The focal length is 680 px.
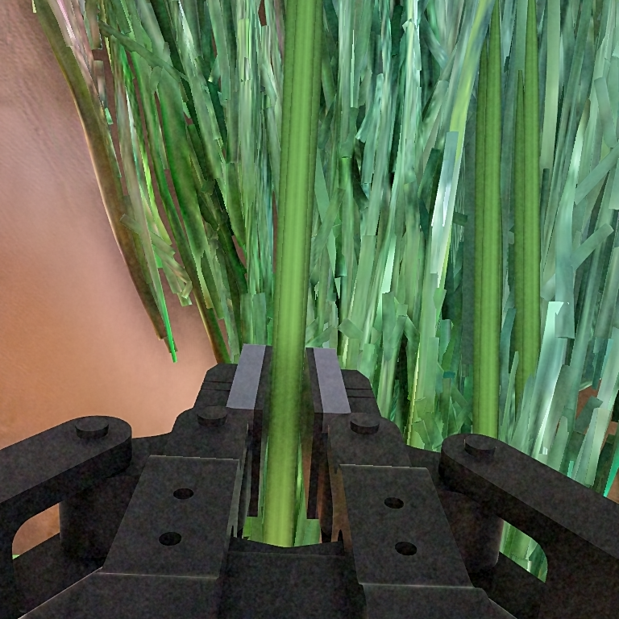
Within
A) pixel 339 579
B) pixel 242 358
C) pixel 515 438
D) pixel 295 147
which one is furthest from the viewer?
pixel 515 438

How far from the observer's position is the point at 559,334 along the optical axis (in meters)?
0.202

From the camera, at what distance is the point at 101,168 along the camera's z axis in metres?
0.243

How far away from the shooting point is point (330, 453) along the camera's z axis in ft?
0.360

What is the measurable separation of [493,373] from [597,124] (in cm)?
9.8

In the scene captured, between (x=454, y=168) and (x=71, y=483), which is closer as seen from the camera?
(x=71, y=483)

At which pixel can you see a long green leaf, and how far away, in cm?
(279, 513), 15.5 cm

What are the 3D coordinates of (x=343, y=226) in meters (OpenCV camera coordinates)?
(0.011, -0.027, 0.223)

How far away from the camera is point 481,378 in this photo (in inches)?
8.13

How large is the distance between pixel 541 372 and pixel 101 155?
16.6 centimetres

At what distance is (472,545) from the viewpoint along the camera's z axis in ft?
0.357

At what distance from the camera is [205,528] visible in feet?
0.254

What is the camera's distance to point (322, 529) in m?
0.118

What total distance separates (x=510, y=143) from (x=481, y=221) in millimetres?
37

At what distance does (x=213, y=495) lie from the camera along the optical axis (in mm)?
84

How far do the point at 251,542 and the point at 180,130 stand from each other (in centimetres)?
18.6

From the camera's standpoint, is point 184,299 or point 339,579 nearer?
point 339,579

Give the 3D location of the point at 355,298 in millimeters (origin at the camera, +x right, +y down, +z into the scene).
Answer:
(14, -3, 213)
